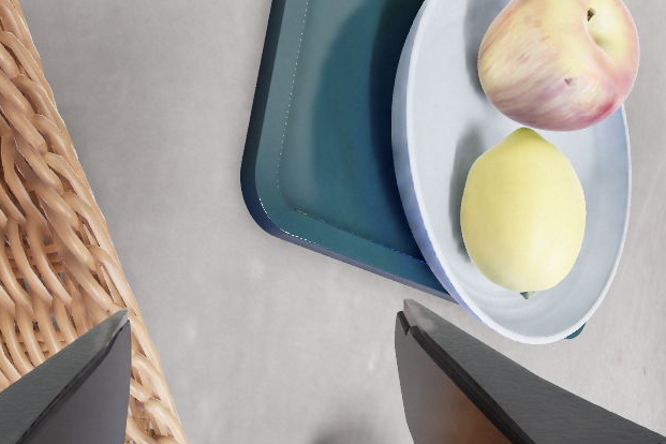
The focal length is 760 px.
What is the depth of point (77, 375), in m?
0.108
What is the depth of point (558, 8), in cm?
34.1
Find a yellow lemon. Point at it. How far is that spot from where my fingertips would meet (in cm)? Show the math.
Where the fingertips would meet: pixel (269, 342), depth ≈ 13.7 cm
Yellow lemon: pixel (518, 177), depth ≈ 34.5 cm
Ahead = object depth - fingertip depth = 34.5 - 13.7 = 20.8 cm
Right of the fingertips ≈ 11.2 cm
Down from the fingertips ≈ -5.1 cm
Distance = sqrt(ahead^2 + right^2 + down^2) = sqrt(20.8^2 + 11.2^2 + (-5.1)^2) = 24.2 cm
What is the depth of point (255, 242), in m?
0.314
